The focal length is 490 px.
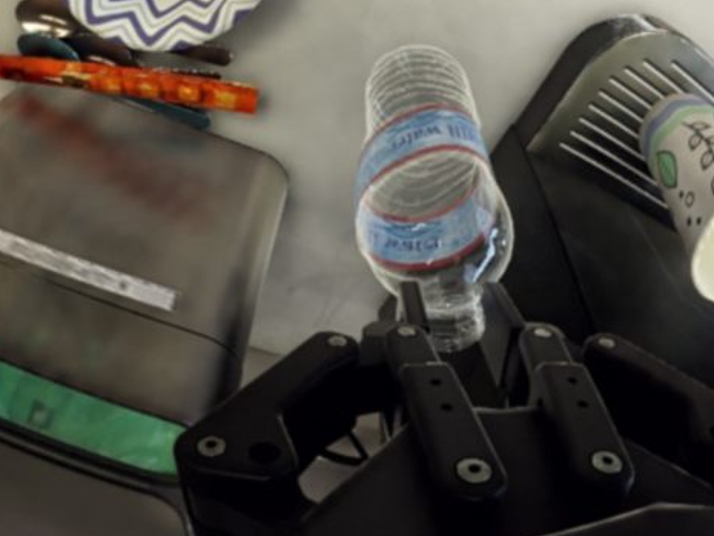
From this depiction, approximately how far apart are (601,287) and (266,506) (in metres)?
0.199

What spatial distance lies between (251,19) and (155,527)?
0.322m

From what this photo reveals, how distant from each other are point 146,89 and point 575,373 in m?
0.291

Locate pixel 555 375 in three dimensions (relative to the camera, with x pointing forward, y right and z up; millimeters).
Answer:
(101, 44, -24)

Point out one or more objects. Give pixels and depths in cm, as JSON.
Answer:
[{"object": "orange packet", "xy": [114, 79], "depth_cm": 27.5}, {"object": "spoon", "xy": [40, 40], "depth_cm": 26.2}, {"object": "clear plastic water bottle", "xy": [426, 119], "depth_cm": 20.9}]

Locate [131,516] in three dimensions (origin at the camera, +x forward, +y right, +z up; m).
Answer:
(0.256, -0.138, -0.154)

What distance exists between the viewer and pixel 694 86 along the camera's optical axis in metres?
0.251

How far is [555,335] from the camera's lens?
0.127 meters

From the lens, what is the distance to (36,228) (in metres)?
0.222

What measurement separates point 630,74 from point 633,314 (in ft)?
0.477

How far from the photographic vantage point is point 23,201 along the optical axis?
0.227 m

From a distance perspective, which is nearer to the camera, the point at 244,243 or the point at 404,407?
the point at 404,407

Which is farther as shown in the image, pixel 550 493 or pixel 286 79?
pixel 286 79

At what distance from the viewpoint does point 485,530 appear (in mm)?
70

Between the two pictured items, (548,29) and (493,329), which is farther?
(548,29)

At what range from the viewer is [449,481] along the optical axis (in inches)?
2.87

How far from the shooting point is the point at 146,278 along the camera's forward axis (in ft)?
0.777

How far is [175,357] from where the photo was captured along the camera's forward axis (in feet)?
0.712
